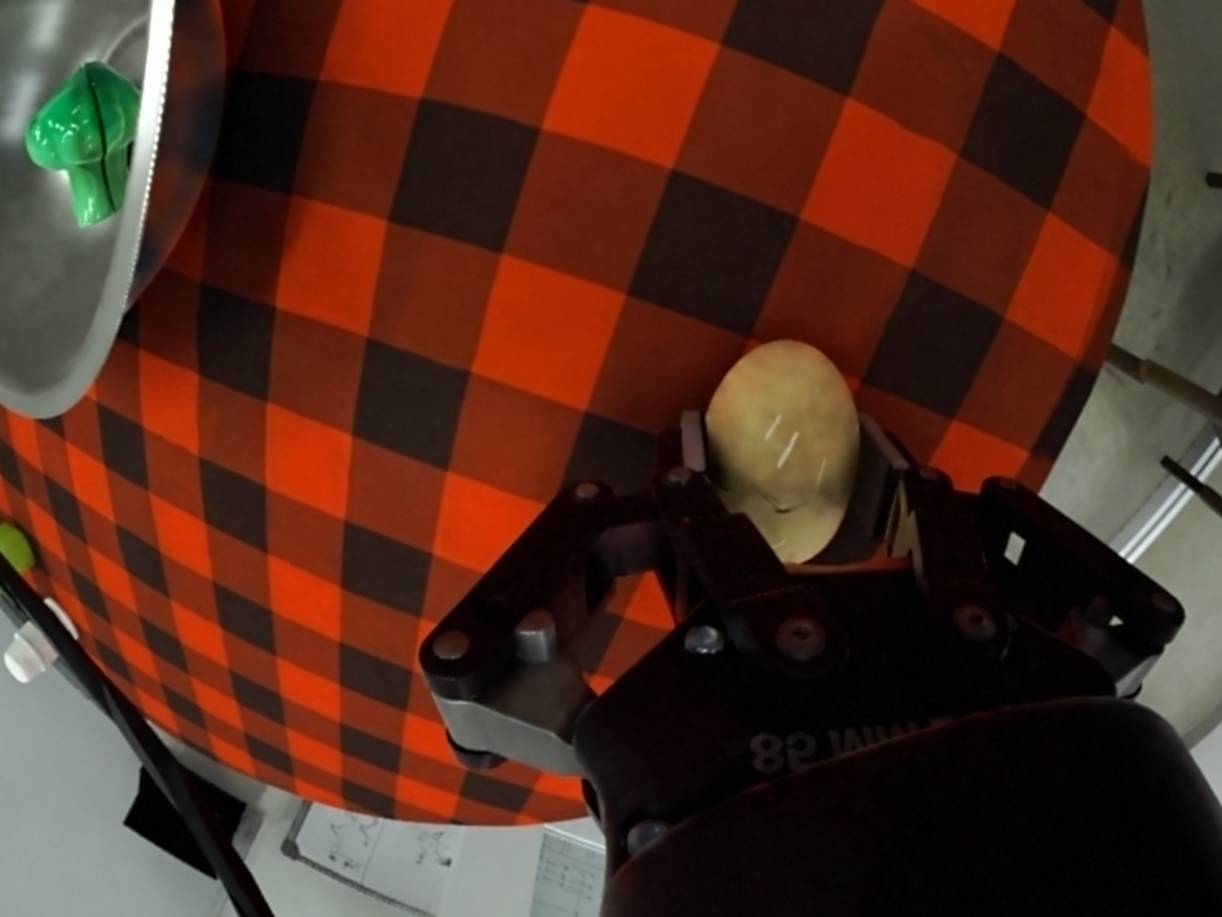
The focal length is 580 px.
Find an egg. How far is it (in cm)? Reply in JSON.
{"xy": [760, 435], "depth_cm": 13.6}
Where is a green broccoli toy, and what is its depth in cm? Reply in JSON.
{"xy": [63, 146], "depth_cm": 10.4}
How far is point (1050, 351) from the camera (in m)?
0.173
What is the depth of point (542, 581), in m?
0.092
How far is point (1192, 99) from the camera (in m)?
0.675
